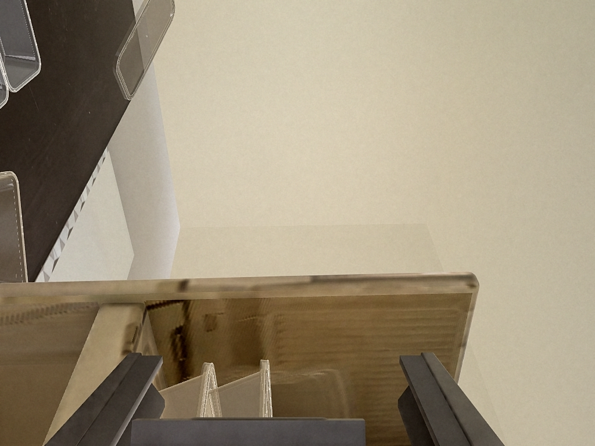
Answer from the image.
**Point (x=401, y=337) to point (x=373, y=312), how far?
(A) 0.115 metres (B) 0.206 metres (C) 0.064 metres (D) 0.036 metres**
D

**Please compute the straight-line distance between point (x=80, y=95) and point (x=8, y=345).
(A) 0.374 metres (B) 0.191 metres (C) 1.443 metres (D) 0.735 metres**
D

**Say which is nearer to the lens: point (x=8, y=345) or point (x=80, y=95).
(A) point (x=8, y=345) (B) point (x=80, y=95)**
A

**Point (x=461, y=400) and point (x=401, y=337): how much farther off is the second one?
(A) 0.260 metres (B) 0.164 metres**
A

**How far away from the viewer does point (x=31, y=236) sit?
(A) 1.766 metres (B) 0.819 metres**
B

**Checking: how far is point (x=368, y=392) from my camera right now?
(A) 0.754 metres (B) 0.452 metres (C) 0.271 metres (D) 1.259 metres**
B

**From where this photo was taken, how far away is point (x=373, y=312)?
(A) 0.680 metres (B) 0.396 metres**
B

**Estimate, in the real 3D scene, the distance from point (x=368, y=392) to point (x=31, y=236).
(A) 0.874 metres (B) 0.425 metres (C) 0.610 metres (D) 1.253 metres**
C

